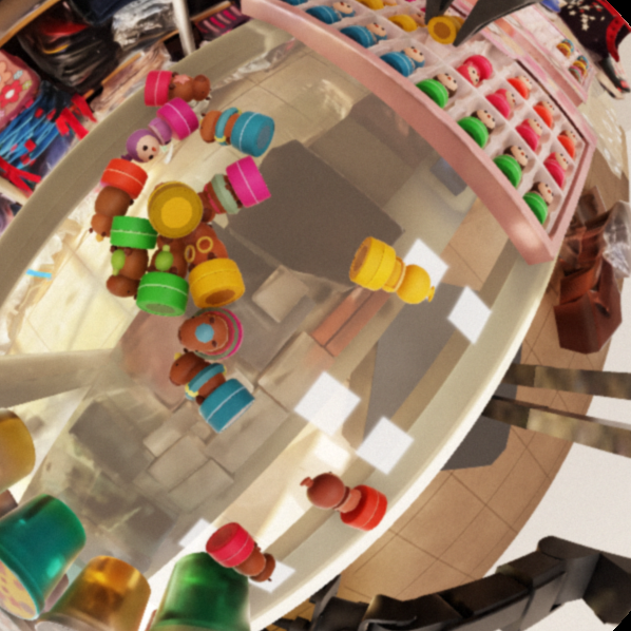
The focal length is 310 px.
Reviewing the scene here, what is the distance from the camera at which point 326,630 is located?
0.21m

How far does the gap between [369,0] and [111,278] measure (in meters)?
0.26

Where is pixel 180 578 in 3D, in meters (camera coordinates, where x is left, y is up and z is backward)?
(0.060, -0.126, -0.101)

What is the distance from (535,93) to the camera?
17.8 cm

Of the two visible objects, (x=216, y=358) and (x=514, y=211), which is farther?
(x=514, y=211)

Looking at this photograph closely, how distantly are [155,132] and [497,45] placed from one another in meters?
0.28

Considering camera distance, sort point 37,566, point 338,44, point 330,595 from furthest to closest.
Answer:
point 330,595 → point 338,44 → point 37,566

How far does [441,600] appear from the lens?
23.9cm

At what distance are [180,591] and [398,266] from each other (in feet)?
0.59

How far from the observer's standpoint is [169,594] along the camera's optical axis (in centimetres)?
9.0

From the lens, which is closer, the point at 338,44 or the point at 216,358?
the point at 216,358

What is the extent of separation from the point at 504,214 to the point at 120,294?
0.21m

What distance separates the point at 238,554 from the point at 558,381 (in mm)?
669

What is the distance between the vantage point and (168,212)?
0.11 metres

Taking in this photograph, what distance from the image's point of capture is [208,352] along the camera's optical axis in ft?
0.37

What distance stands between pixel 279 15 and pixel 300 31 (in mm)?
20

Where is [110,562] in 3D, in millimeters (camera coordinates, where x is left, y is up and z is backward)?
(110, -140, -107)

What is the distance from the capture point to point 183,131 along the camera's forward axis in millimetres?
128

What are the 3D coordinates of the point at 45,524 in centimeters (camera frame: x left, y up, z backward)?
(13.0, -10.5, -8.7)

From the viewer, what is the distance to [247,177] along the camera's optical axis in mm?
121

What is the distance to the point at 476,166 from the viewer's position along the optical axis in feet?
0.50

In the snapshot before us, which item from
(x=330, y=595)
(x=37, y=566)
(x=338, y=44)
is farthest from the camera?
(x=330, y=595)

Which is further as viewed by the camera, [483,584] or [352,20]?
[483,584]
